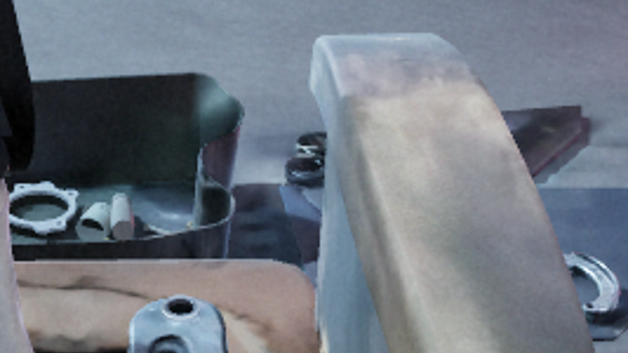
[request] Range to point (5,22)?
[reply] roughly 0.38 m
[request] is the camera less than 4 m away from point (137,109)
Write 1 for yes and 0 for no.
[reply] 1
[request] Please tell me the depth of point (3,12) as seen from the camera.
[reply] roughly 0.38 m
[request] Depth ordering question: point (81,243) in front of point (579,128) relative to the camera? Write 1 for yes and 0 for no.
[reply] 1
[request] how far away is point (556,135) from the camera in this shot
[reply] roughly 1.96 m
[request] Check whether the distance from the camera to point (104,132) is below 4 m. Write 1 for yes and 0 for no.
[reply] 1
